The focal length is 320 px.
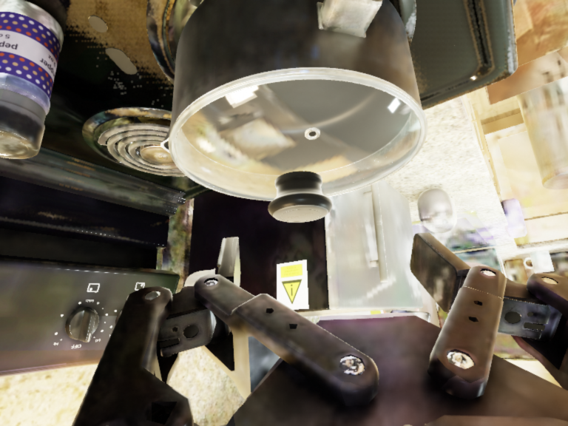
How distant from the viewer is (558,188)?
4.676 feet

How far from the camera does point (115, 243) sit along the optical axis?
57.9cm

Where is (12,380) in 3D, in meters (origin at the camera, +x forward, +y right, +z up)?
(0.472, -0.394, -0.243)

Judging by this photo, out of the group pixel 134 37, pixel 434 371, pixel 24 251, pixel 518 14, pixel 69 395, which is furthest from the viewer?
pixel 518 14

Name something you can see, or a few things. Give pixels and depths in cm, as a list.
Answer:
- glass lid [368,132]: 21.9 cm
- stove knob [84,316]: 46.5 cm
- stove burner coil [155,159]: 45.6 cm

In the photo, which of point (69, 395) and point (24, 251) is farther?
point (69, 395)

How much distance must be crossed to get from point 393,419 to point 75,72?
376 mm

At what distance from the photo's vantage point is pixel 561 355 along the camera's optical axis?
11.1 cm

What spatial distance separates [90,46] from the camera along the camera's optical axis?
11.22 inches

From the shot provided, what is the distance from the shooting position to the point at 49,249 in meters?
0.501

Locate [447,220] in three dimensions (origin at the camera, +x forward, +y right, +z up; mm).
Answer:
(763, 385, -18)

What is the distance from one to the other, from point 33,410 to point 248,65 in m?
0.596

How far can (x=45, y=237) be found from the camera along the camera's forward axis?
50.1 cm

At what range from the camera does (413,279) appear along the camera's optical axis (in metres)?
0.749

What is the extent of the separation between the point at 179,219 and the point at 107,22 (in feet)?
1.781

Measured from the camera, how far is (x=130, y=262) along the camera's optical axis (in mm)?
599

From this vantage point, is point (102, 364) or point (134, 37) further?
point (134, 37)

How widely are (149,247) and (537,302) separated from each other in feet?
2.019
